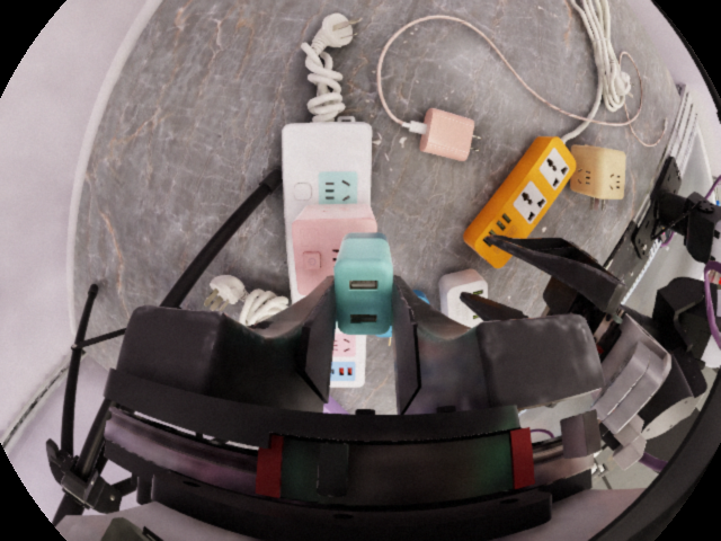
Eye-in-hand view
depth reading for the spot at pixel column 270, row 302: 264 mm
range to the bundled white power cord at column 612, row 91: 185 mm
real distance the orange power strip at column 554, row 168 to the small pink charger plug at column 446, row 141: 130 mm
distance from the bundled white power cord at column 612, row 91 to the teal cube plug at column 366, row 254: 383 mm
